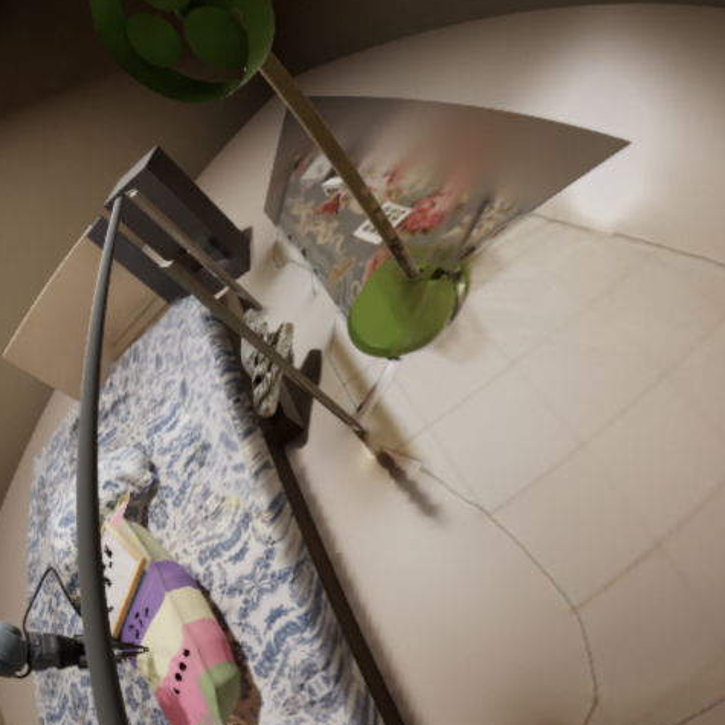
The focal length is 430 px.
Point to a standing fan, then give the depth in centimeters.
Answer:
[215, 37], 59.7 centimeters

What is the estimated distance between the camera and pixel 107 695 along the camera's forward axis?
0.818 feet

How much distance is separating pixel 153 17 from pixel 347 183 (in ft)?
1.97

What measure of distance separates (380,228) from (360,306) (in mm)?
285

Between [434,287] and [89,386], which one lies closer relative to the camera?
[89,386]

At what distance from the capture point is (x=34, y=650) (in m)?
0.45

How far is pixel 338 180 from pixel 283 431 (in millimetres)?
1122

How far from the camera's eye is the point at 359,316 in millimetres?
1305

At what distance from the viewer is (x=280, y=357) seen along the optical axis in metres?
0.85

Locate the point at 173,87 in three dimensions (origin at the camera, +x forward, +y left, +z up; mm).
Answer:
(741, 391, 605)

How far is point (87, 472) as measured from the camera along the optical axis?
17.09 inches

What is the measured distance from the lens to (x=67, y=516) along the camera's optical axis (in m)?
0.99

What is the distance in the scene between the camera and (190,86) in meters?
0.75

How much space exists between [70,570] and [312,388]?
3.028 ft

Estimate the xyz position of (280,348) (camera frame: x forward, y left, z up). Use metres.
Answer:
(1.222, 0.236, 0.041)

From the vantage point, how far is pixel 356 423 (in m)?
1.09

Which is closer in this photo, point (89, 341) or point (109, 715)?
point (109, 715)

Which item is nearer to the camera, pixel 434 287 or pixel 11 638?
pixel 11 638
